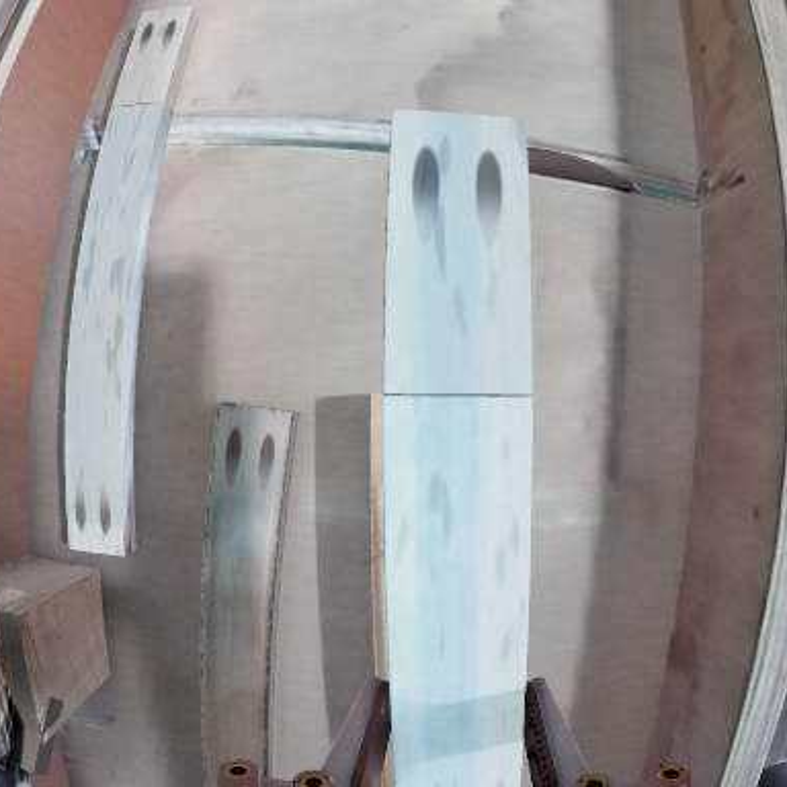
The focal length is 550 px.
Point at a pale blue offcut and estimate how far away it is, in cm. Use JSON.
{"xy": [462, 294], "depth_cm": 15.5}
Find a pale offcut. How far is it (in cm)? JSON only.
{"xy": [150, 68], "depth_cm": 29.0}
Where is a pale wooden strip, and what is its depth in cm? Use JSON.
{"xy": [130, 162], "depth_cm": 28.8}
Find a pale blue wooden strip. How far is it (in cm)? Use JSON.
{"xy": [443, 531], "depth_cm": 15.3}
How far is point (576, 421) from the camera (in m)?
0.351
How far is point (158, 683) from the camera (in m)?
0.301
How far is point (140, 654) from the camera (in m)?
0.300
